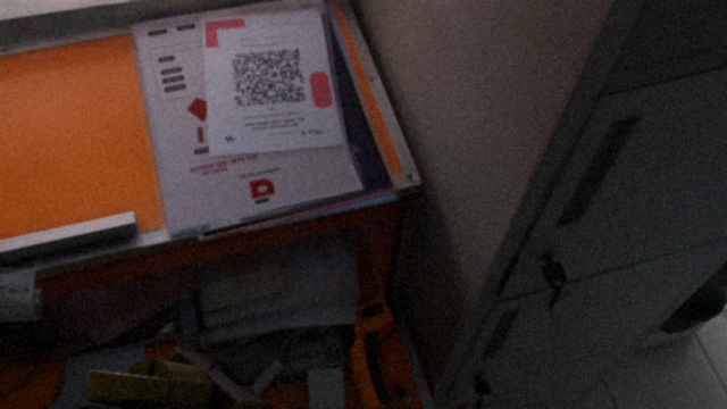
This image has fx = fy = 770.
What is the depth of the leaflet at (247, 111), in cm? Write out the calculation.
True span ≈ 22.2 cm
Edge pixels: (148, 130), (341, 95)
Apparent span = √((341 − 148)² + (130 − 95)²) = 196 px
Depth = focal length × true span / apparent span = 770 × 22.2 / 196 = 87.2 cm
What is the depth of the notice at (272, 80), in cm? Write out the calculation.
True span ≈ 14.7 cm
Edge pixels: (205, 86), (331, 76)
Apparent span = √((331 − 205)² + (86 − 76)²) = 126 px
Depth = focal length × true span / apparent span = 770 × 14.7 / 126 = 89.8 cm
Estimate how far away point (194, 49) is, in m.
0.920
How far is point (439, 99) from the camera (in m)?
0.783
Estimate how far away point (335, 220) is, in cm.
87.0
